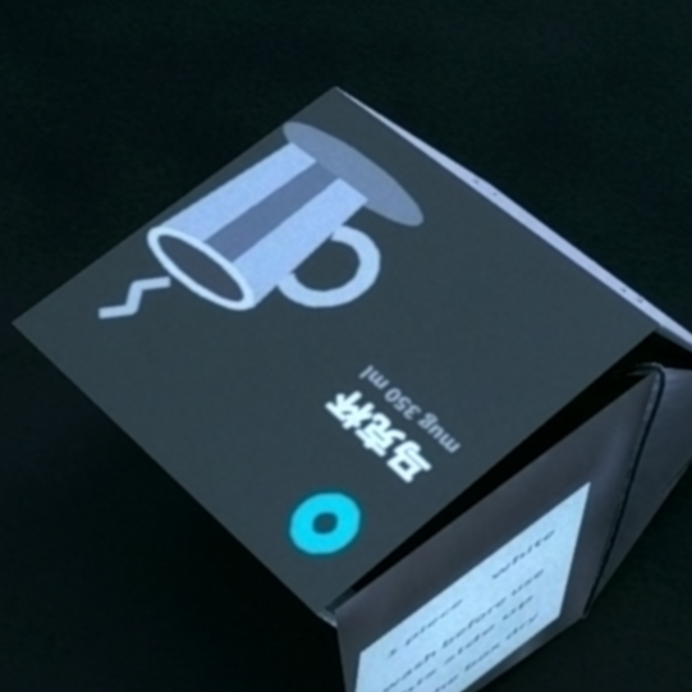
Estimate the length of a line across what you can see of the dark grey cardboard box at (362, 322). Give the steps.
True span ≈ 14.2 cm
Opposite edges: (240, 156), (578, 618)
Apparent span = √((578 - 240)² + (618 - 156)²) = 572 px
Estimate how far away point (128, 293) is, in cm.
60.7
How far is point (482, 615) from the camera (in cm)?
62.3
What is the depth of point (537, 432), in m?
0.687
